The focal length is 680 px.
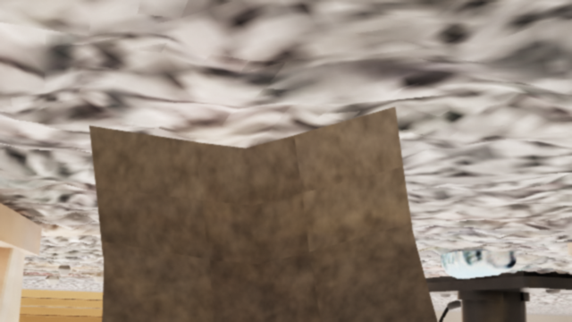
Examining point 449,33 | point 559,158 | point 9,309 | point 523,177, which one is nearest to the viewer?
point 449,33

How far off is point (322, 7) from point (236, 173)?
0.043m

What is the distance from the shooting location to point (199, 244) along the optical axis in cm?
13.3

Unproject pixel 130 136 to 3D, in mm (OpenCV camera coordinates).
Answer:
(-30, -5, 130)

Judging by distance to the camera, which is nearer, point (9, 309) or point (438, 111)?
point (438, 111)

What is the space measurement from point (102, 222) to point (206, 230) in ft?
0.066

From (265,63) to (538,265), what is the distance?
467 mm

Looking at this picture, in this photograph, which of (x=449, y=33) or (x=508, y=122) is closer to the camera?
(x=449, y=33)

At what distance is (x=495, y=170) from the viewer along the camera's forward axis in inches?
8.23

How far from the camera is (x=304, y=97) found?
143 millimetres

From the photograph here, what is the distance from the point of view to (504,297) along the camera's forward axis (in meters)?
0.650

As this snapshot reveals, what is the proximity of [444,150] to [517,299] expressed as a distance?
509 millimetres

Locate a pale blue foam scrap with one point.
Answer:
(475,262)

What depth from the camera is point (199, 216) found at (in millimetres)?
134

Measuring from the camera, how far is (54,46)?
125mm

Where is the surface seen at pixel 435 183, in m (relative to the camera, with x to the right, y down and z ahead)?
(0.052, 0.008, 0.236)

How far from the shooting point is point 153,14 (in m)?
0.110

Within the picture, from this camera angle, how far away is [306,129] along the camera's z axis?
0.175m
